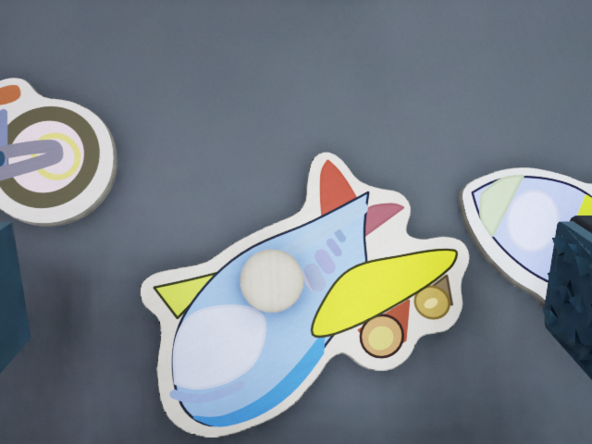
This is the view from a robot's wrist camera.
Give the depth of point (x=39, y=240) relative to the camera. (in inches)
Approx. 5.5 in.
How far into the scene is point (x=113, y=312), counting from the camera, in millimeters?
Approx. 136 mm.
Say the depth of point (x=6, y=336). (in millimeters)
Approx. 88 mm.
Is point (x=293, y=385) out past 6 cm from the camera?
Yes.
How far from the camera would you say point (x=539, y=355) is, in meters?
Approx. 0.135 m.
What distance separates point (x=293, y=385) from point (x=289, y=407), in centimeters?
Approx. 0.5 cm.
